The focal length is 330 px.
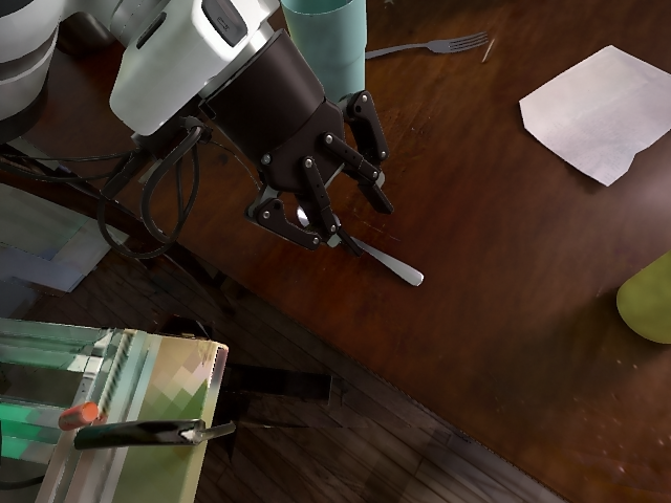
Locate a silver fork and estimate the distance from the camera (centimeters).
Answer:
(434, 46), 46.3 centimeters

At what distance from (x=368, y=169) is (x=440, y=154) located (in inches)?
6.32

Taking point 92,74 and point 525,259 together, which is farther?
point 92,74

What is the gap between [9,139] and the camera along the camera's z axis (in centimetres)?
20.8

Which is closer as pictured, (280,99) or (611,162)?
(280,99)

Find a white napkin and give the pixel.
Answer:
(605,116)

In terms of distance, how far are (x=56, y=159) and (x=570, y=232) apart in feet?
1.628

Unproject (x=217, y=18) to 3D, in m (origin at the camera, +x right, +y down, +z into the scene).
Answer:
(-0.051, -0.101, 0.144)

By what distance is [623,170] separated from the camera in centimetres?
34.8

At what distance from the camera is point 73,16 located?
1.685 ft

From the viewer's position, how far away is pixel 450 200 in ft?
1.230

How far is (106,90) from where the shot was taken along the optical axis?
1.742ft

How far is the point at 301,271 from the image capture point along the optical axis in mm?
367

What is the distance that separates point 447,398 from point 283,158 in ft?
0.820

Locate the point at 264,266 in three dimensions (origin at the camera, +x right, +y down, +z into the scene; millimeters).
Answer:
(-80, 17, 376)

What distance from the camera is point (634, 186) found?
1.154 ft

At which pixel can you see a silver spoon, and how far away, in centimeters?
[406,272], 34.5 centimeters

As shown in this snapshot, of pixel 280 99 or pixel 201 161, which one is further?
pixel 201 161

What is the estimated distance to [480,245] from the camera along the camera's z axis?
0.350 meters

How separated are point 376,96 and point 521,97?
17.9cm
